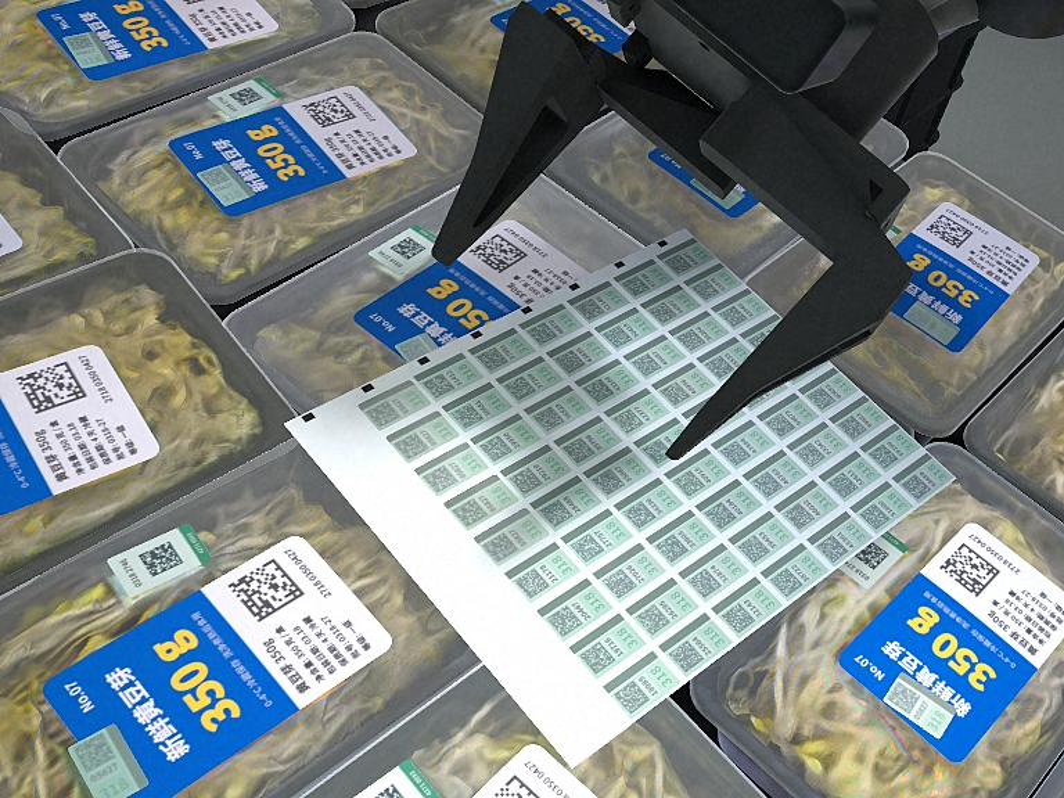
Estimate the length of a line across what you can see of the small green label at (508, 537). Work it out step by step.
Actual size: about 2.5 cm
Opposite edges: (485, 552), (537, 520)
Apparent size = sqrt((537 - 485)^2 + (552 - 520)^2) = 61 px
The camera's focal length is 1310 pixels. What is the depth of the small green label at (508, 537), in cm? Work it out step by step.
Depth = focal length * actual size / apparent size = 1310 * 2.5 / 61 = 53.7 cm
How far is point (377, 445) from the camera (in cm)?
51.6
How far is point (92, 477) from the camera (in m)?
0.485
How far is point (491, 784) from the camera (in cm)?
44.7
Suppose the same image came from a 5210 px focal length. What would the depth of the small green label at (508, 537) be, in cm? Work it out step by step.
Depth = focal length * actual size / apparent size = 5210 * 2.5 / 61 = 213.5 cm
